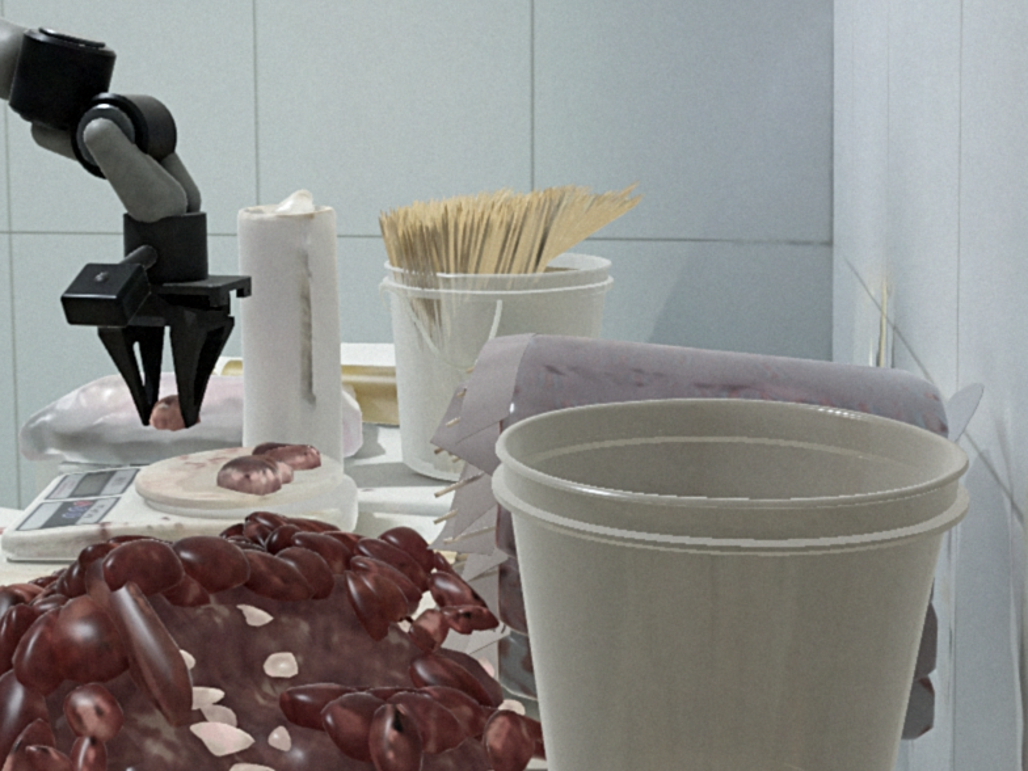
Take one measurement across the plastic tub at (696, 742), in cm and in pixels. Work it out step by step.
Real size ≈ 14.3 cm
Edge pixels: (531, 651), (917, 651)
Size in pixels = 917 - 531 = 386 px
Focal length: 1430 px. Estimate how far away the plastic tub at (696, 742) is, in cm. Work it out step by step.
Distance from the camera = focal length · real size / size in pixels = 1430 · 14.3 / 386 = 53.0 cm
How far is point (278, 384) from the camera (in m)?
1.102
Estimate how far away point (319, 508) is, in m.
0.966
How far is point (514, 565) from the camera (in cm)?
70.8
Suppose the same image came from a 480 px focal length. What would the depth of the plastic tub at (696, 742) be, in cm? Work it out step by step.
Distance from the camera = focal length · real size / size in pixels = 480 · 14.3 / 386 = 17.8 cm
